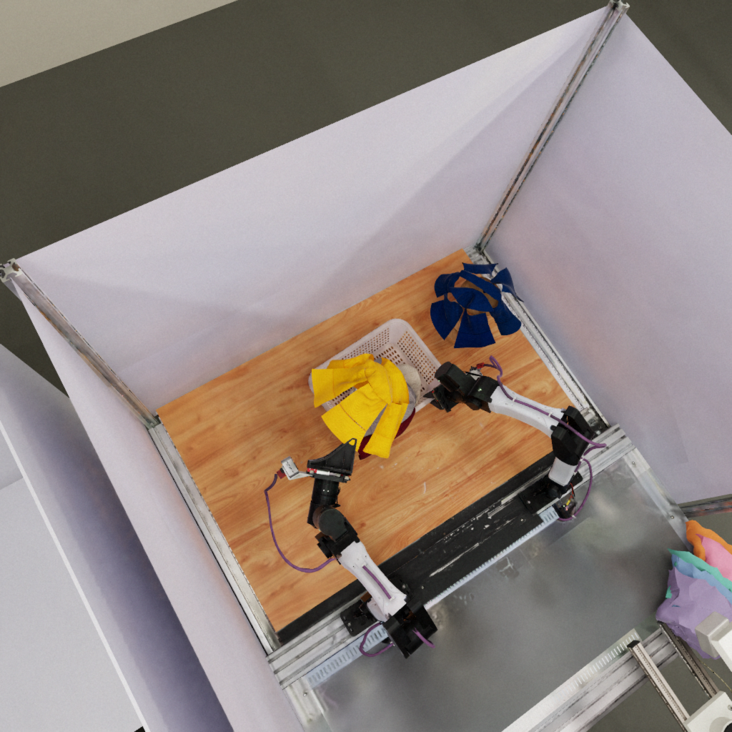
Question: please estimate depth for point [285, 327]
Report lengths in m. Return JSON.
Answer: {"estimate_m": 1.84}

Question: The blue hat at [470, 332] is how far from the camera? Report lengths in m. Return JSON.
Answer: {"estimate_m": 1.84}

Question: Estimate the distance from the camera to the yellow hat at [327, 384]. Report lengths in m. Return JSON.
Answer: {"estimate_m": 1.52}

